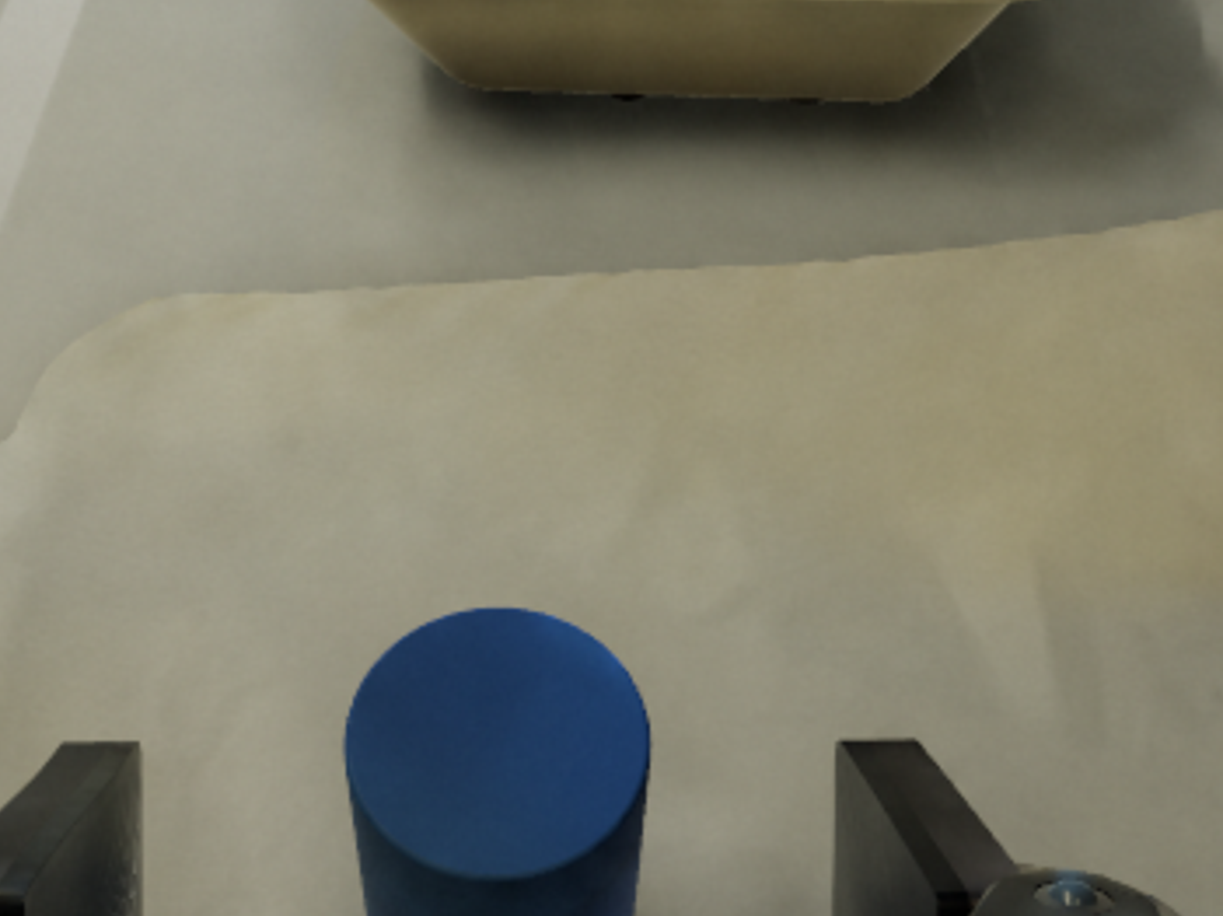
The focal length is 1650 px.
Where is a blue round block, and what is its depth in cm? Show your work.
Location: (525, 854)
Edges: (346, 779), (649, 779)
Apparent size = 649 - 346 = 303 px
Real size ≈ 2.8 cm
Distance = focal length · real size / apparent size = 1650 · 2.8 / 303 = 15.2 cm
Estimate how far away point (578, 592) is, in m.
0.237
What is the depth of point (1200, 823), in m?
0.211
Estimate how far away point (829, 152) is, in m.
0.313
